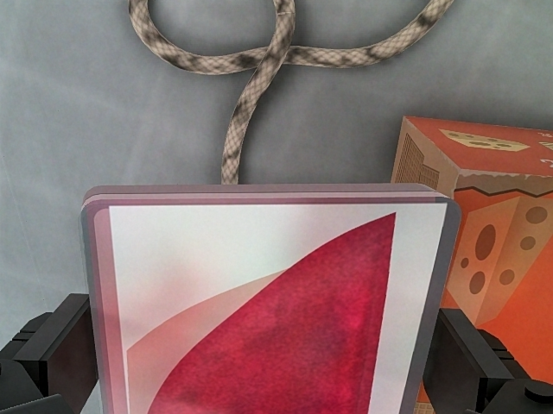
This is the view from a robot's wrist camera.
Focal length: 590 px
Q1. Say the depth of the beige rope near column 269, row 56. In cm, please. Return JSON.
A1. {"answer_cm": 17.8}

Q2. So which is further, pixel column 506, row 301 or pixel column 198, row 135? Return JSON.
A2. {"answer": "pixel column 198, row 135"}

Q3. Is pixel column 541, row 188 farther from the camera than pixel column 165, row 177, or is it the other way around? Return JSON.
A3. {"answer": "pixel column 165, row 177"}

Q4. How far off is pixel column 122, row 47 from whoever took this picture (cm)? Return JSON.
A4. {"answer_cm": 19.2}

Q5. So how far is pixel column 122, row 47 from the beige rope near column 269, row 56 (cm)? Return JSON.
A5. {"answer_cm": 5.0}

